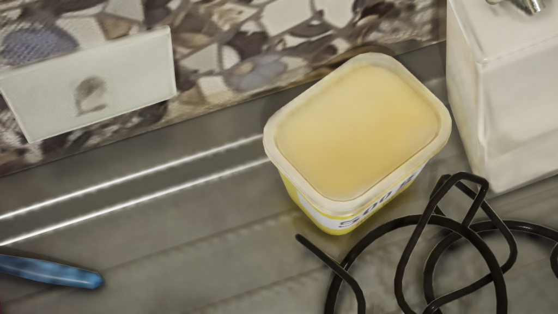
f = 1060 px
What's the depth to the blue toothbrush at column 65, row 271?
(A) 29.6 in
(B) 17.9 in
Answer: (A)
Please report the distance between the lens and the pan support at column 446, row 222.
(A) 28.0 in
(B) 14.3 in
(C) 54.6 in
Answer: (A)
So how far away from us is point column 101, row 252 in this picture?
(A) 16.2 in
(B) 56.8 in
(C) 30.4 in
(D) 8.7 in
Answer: (C)
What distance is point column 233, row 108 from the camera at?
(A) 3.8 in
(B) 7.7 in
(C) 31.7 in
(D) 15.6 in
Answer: (C)
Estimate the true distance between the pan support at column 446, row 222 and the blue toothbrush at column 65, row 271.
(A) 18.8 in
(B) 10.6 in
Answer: (B)
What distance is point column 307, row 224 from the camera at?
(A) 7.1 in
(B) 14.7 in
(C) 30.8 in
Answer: (C)
